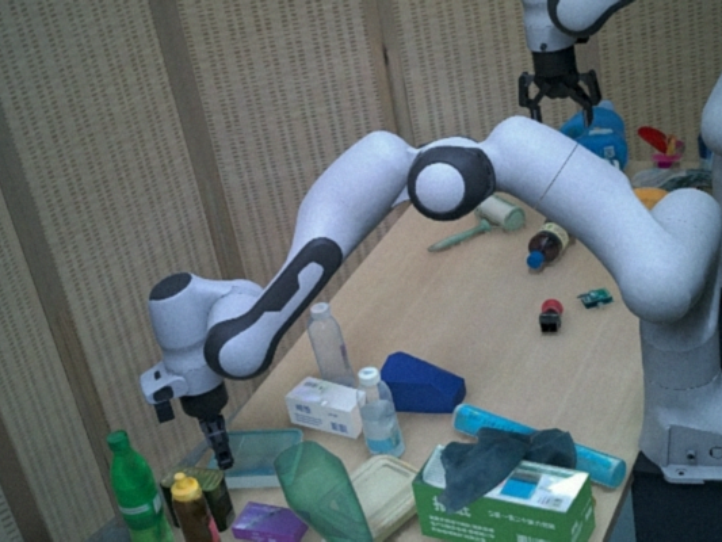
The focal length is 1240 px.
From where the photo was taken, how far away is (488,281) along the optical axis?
2.40m

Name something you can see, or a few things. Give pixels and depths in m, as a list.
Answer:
- white box [325, 404]: 2.048 m
- dark grey blue cloth [497, 450]: 1.766 m
- green soda bottle [130, 485]: 1.800 m
- green plastic container [335, 519]: 1.717 m
- clear water bottle [384, 438]: 1.950 m

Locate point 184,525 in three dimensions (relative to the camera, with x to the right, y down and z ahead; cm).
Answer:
(-25.6, 36.9, 180.7)

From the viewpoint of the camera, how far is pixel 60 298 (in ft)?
9.44

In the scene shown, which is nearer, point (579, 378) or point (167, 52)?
point (579, 378)

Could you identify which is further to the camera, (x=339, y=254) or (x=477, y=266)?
(x=477, y=266)

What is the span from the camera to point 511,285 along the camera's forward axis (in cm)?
237.4

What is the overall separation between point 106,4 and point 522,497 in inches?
63.94

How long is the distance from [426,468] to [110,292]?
1.40 m

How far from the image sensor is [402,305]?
7.815 feet

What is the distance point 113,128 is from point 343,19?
0.59 metres

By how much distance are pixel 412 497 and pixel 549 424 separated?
29.2 centimetres

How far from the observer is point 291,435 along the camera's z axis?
79.96 inches

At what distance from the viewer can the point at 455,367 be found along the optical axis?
2.17 meters

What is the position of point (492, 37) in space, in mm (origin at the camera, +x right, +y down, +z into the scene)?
(312, -555, 2952)

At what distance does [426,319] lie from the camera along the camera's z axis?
232.5cm

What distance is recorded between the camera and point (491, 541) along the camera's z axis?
1752mm

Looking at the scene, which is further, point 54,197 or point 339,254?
point 54,197
